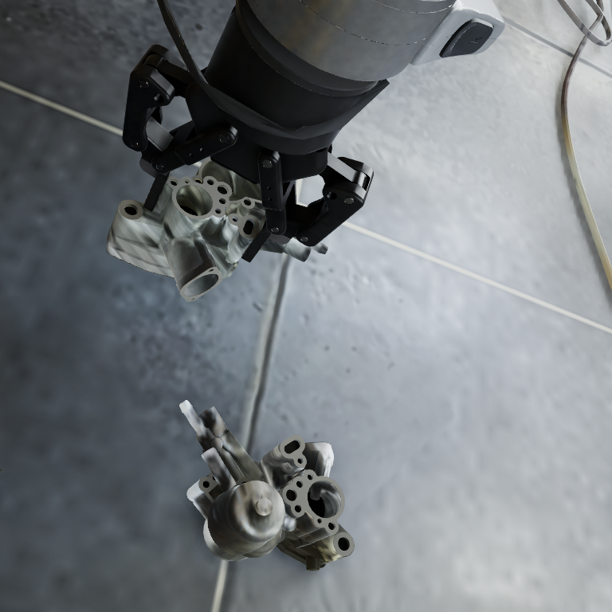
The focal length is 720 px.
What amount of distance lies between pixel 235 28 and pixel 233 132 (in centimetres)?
6.6

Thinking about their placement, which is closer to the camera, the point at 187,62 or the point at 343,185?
the point at 187,62

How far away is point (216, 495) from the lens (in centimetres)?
46.5

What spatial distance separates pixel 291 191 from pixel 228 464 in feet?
0.57

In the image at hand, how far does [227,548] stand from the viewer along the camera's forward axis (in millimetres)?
421

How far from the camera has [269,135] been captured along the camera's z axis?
13.67 inches

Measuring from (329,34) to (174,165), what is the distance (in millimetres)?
156

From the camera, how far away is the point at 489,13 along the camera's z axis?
336 mm

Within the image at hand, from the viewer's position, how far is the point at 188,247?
45.7 centimetres

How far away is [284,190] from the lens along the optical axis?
1.373 ft

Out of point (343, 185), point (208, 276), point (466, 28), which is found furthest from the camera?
point (208, 276)

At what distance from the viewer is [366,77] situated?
310 mm

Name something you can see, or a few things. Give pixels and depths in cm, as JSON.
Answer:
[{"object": "carburettor", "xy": [275, 496], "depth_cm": 41.5}]

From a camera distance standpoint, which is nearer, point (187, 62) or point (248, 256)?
point (187, 62)

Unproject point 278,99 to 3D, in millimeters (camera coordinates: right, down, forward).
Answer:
(-13, -94, 329)

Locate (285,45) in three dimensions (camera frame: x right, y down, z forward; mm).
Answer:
(-8, -108, 299)

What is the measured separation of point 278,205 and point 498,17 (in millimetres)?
151

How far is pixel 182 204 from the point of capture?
0.47 m
